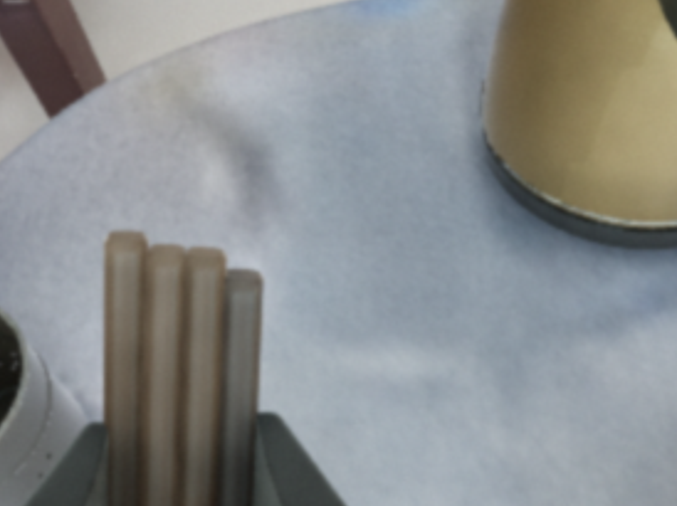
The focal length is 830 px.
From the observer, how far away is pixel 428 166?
0.502 m

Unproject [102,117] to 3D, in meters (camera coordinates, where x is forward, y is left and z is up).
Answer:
(0.543, 0.160, 0.092)

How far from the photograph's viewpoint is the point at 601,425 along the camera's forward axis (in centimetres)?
42.0

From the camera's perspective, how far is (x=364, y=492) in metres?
0.409

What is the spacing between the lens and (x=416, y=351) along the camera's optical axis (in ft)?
1.455

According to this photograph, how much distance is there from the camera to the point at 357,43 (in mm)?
558

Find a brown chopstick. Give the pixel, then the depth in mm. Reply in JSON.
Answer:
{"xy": [124, 309], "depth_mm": 103}

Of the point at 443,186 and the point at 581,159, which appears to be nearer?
the point at 581,159

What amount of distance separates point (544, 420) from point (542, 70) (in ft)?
0.540

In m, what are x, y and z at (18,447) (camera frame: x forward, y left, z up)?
(0.348, 0.138, -0.085)

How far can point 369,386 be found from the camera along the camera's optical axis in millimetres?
435

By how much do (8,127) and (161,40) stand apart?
308 millimetres

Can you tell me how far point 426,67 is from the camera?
54.2 cm

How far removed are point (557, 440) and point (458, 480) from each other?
4.9 centimetres

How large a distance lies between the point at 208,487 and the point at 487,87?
15.02 inches

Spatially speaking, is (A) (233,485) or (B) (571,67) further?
(B) (571,67)

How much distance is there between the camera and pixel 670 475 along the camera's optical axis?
0.408 meters

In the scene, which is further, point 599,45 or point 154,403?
point 599,45
